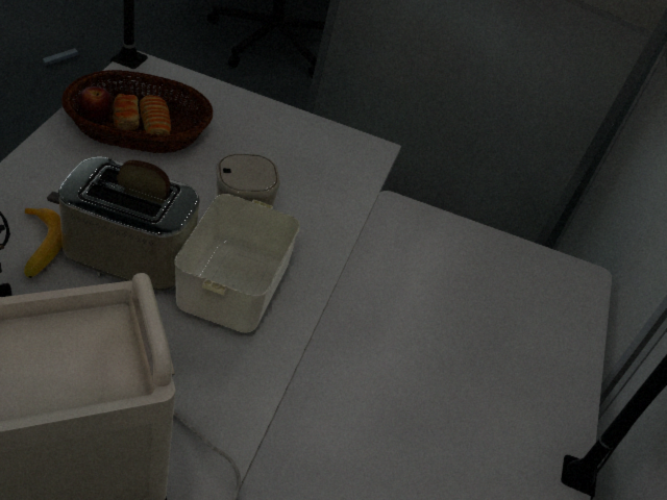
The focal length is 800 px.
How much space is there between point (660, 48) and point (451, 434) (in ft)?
4.396

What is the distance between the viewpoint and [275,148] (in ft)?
6.597

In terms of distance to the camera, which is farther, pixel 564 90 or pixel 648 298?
pixel 564 90

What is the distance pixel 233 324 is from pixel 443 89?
138.5cm

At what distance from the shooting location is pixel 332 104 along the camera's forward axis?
2907 millimetres

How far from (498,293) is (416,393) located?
36.5 centimetres

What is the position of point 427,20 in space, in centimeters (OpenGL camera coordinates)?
(29.7, 72.4, -252.3)

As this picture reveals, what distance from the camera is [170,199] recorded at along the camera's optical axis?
154.3 cm

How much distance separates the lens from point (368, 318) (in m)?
1.670

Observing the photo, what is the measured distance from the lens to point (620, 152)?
227.8cm

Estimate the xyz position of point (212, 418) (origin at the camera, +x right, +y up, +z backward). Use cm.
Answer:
(-21.7, -30.1, -143.3)

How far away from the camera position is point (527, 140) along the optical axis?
2565 millimetres

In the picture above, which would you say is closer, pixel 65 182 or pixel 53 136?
pixel 65 182

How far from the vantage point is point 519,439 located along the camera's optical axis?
4.999 ft

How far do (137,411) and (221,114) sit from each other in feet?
4.220

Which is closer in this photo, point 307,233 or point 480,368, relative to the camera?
point 480,368

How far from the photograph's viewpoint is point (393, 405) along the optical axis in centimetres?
152.5
